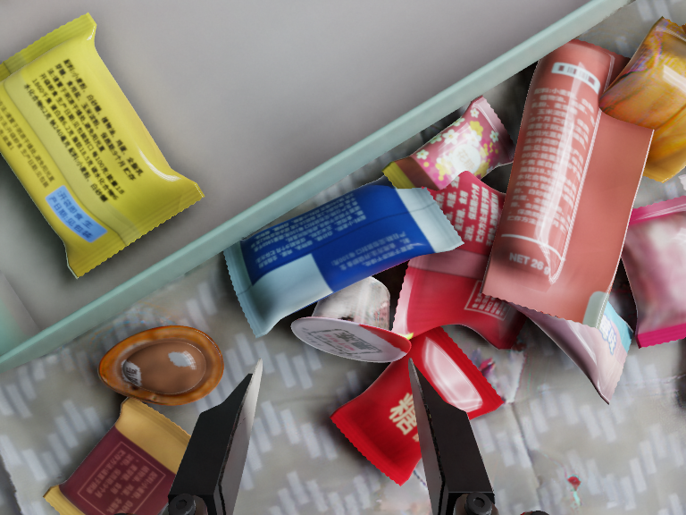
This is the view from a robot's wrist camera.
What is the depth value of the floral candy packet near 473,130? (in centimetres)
17.5 cm
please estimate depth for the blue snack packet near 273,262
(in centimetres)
16.6 cm
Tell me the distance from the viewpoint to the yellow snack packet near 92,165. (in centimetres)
16.3 cm
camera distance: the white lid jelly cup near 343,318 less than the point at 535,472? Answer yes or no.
yes
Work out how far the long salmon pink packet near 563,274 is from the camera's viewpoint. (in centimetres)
15.8 cm
